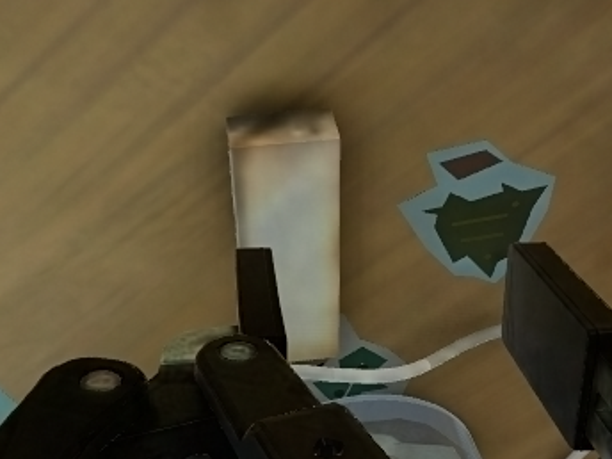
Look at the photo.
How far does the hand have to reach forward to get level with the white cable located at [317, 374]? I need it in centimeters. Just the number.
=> 3.9
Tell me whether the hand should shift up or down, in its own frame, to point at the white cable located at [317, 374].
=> down
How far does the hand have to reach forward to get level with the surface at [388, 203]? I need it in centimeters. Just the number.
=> 6.6
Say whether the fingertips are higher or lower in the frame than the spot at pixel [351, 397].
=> Higher
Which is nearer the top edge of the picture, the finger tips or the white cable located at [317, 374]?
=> The finger tips
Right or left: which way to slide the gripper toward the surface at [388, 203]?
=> right
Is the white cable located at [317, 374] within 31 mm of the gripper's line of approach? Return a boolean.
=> False
